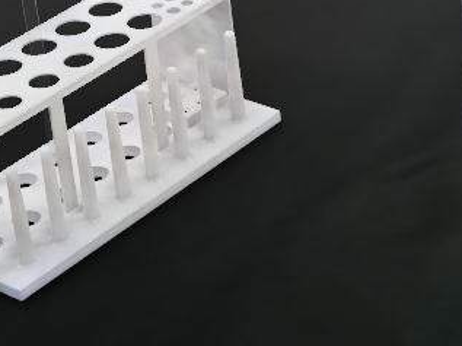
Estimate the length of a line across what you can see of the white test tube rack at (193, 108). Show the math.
Real size ≈ 13.4 cm
Edges: (18, 37), (126, 228)
Size in pixels = √((126 − 18)² + (228 − 37)²) = 219 px
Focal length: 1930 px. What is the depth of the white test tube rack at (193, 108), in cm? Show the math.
Distance = focal length × real size ÷ size in pixels = 1930 × 13.4 ÷ 219 = 118.1 cm
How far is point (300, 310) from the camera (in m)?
1.04
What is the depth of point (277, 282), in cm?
106.1
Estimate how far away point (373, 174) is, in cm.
115.4
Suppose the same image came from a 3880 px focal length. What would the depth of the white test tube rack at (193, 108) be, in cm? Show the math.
Distance = focal length × real size ÷ size in pixels = 3880 × 13.4 ÷ 219 = 237.4 cm
